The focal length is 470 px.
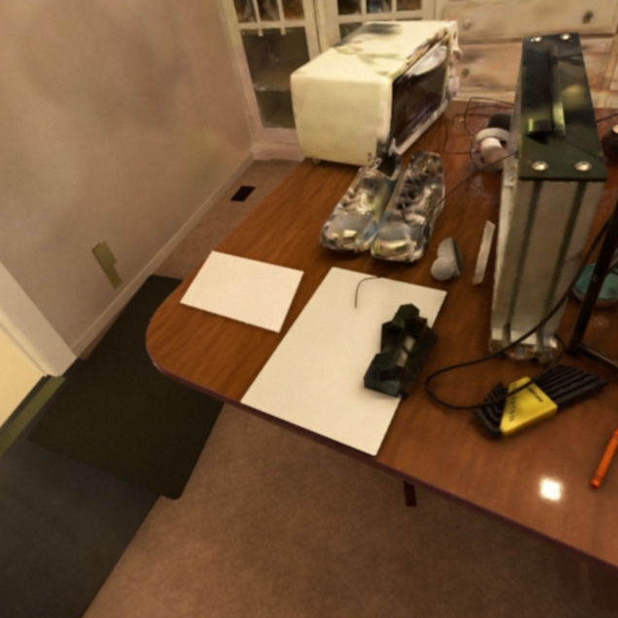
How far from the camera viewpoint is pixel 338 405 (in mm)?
622

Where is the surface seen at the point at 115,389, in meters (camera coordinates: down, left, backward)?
(0.300, 0.718, -1.718)

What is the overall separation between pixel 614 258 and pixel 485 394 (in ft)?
0.72

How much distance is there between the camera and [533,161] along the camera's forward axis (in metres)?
0.49

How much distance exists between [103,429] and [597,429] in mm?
1509

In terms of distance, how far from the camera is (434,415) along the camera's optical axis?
59.7 centimetres

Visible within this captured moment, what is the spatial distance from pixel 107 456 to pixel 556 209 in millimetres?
1505

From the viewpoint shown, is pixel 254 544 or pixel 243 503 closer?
pixel 254 544

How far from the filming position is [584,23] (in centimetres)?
180.1

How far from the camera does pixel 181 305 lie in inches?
32.55

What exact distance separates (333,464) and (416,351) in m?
0.85

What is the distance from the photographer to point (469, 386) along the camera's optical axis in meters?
0.62

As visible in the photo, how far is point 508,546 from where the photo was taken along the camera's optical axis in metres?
1.17

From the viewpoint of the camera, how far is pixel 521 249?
545 mm

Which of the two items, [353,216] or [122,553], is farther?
[122,553]

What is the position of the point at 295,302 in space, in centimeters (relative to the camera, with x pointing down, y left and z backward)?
(-1.1, 2.3, -78.5)

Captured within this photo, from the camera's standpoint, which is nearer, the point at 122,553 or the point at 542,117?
the point at 542,117
